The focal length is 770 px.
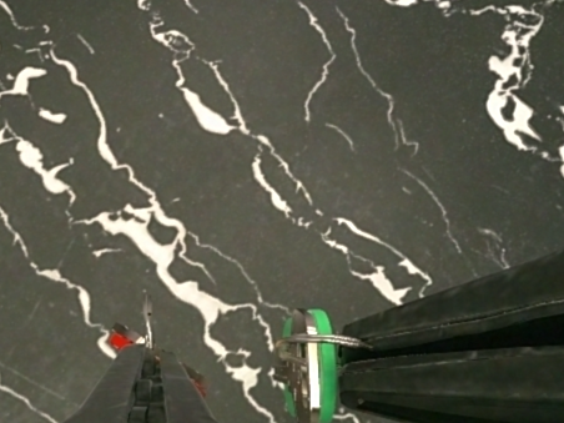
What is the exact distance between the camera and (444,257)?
0.316 metres

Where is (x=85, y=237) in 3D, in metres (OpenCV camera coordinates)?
(-0.078, 0.010, 0.300)

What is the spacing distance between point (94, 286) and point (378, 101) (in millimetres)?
141

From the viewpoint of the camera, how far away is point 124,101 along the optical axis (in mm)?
320

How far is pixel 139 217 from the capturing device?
12.01 inches

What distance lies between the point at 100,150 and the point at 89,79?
0.108 feet

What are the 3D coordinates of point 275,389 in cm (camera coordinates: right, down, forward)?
(-0.3, 6.7, 29.1)

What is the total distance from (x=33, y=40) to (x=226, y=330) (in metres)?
0.149

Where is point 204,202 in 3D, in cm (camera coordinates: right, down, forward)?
(-3.2, -0.4, 31.0)

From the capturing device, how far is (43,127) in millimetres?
311

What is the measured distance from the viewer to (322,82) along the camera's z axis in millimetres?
334

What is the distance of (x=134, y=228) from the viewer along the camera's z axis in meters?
0.303

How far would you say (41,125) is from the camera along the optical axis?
31.2 centimetres

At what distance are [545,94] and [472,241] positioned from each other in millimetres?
74

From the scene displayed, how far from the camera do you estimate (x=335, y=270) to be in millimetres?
309

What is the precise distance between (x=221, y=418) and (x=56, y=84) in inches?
6.04

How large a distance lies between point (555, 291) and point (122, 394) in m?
0.061

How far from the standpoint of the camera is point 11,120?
1.019ft
